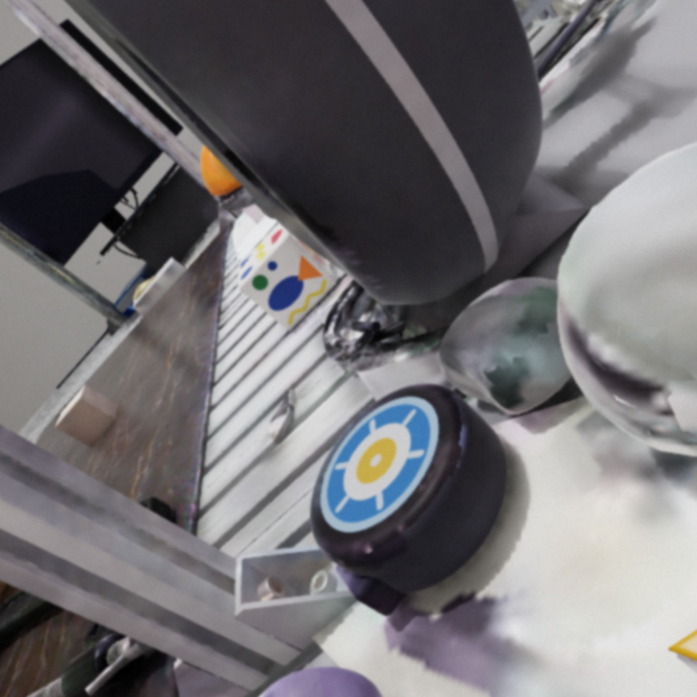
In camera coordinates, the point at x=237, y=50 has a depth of 156 millimetres.
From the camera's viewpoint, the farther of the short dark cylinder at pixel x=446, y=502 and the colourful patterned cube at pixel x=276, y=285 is the colourful patterned cube.
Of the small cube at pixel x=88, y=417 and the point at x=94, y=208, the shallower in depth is the small cube at pixel x=88, y=417.
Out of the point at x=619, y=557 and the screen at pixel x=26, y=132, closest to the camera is the point at x=619, y=557.
